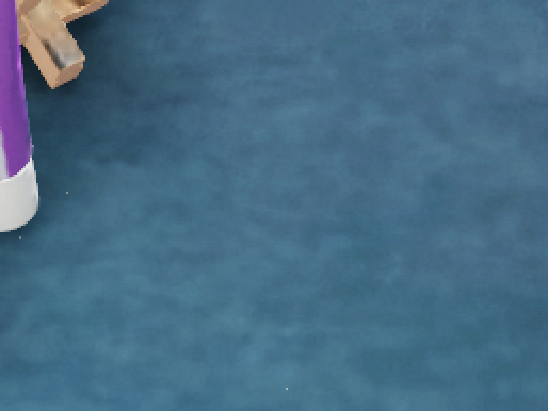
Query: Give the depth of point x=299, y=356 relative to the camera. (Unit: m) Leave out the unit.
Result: 1.36
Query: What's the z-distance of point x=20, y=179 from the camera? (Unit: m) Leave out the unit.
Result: 1.41
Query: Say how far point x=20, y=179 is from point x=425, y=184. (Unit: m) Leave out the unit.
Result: 0.17
